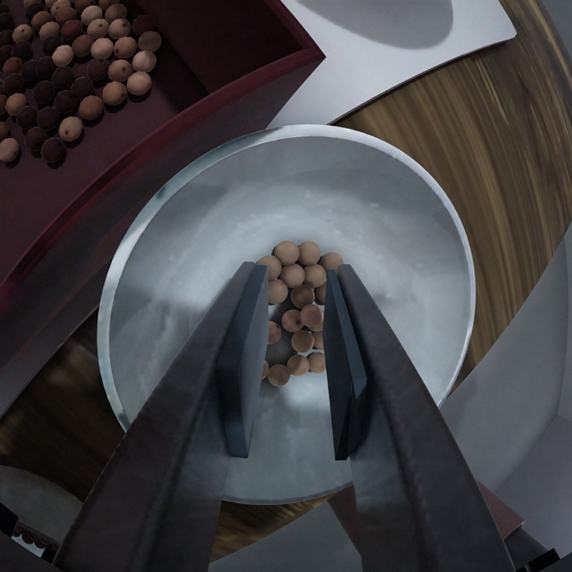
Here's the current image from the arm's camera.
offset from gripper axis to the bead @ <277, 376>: Left by 0.6 cm / down by 3.4 cm.
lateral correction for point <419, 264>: Right.
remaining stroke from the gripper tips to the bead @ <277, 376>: 0.9 cm.
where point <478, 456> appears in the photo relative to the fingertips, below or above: Below.
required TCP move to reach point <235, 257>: Left by 2.0 cm / up by 0.7 cm / forward by 1.9 cm.
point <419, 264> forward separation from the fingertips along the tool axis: 2.2 cm.
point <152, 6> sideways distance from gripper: Left by 4.6 cm.
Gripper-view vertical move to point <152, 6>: Up.
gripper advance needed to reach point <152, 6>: 1.3 cm.
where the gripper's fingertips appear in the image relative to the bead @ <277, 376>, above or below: Above.
